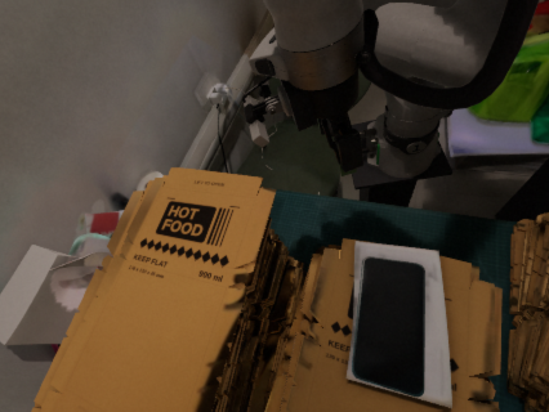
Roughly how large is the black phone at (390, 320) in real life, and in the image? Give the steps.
Real size ≈ 16.4 cm
Opposite edges: (387, 388), (394, 260)
Apparent size = √((394 − 387)² + (388 − 260)²) = 128 px
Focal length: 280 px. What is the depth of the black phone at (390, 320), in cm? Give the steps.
Distance = focal length × real size ÷ apparent size = 280 × 16.4 ÷ 128 = 35.9 cm
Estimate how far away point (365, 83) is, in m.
1.058
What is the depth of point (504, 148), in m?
1.272
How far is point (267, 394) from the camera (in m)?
0.515
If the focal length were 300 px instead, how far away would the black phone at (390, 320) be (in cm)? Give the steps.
Distance = focal length × real size ÷ apparent size = 300 × 16.4 ÷ 128 = 38.4 cm
